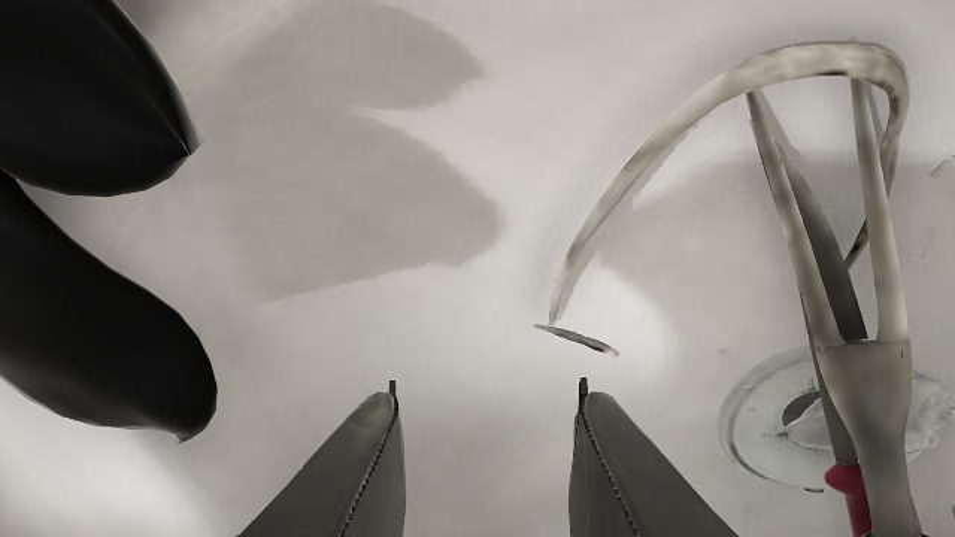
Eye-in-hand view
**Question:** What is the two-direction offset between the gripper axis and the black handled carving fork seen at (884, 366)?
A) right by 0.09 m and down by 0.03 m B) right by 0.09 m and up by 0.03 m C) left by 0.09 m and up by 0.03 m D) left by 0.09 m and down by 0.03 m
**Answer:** A) right by 0.09 m and down by 0.03 m

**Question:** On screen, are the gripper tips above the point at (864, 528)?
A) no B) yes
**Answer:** B) yes

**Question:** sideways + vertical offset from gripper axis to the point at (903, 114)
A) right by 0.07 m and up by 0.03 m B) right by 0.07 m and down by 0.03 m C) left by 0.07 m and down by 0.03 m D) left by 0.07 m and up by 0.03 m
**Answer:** A) right by 0.07 m and up by 0.03 m

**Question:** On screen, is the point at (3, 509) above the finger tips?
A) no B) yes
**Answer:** A) no

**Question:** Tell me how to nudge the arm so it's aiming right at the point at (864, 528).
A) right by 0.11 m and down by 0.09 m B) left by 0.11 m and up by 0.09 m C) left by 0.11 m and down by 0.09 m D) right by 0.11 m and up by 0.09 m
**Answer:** A) right by 0.11 m and down by 0.09 m

